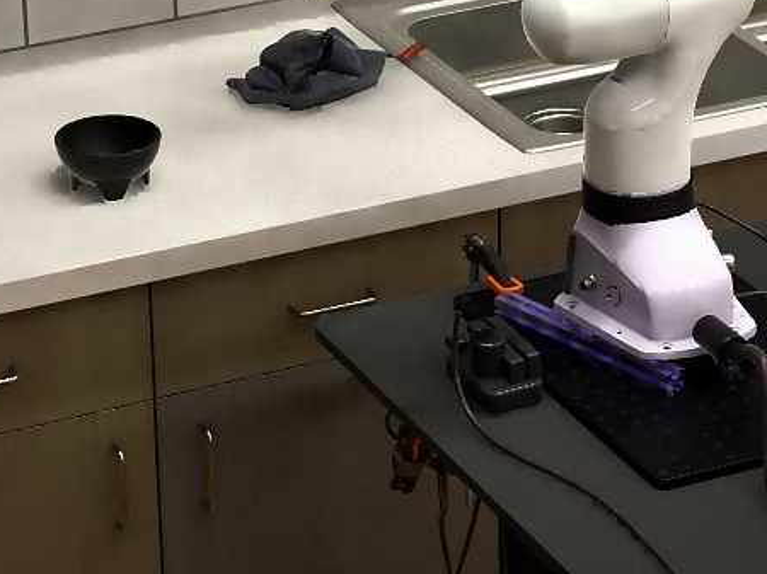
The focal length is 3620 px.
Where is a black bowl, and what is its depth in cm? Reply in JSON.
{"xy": [116, 159], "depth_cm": 405.9}
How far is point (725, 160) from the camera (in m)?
4.279
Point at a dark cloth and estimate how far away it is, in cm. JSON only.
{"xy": [331, 72], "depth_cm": 433.0}
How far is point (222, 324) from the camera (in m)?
4.079
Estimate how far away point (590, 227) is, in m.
3.745
